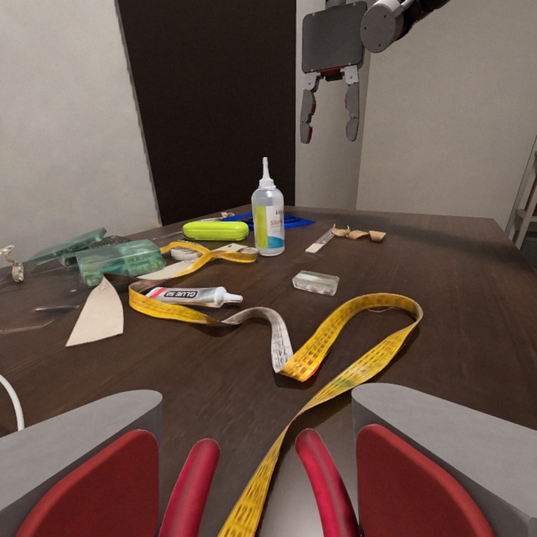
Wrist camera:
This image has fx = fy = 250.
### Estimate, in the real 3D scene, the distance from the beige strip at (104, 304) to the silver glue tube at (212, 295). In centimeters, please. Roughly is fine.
14 centimetres

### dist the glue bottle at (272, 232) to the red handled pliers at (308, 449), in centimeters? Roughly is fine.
40 centimetres

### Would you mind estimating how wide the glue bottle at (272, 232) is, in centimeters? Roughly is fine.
6 centimetres

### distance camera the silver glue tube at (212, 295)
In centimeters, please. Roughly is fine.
30 centimetres

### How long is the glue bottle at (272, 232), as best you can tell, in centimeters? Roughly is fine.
12 centimetres

